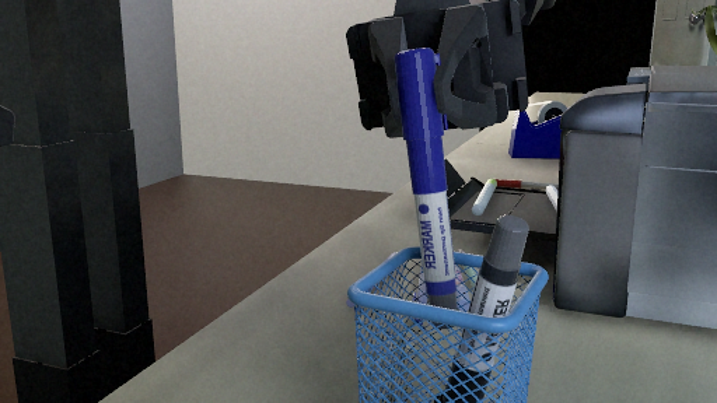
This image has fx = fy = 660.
Query: At what distance from the camera does the blue mesh pen holder at (388, 304) appear in mm?
Result: The blue mesh pen holder at (388, 304) sits about 286 mm away.
Query: Distance of the blue marker at (440, 249) from the lens in mm?
Result: About 323 mm.
Query: How far off is the potted plant at (709, 34) from whoever took this picture in mm?
Result: I'd say 1608 mm.
Query: What's nearer the camera in this picture, the white highlighter at (488, 193) or the surface at (423, 164)?
Result: It looks like the surface at (423, 164) is nearer.
Query: For this image, is the camera closer to the surface at (443, 83) or not, when compared with the black marker at (504, 241)?
Result: no
Query: Assess if the tape at (545, 109) is at a larger distance from the camera than the surface at (615, 365).
Result: yes
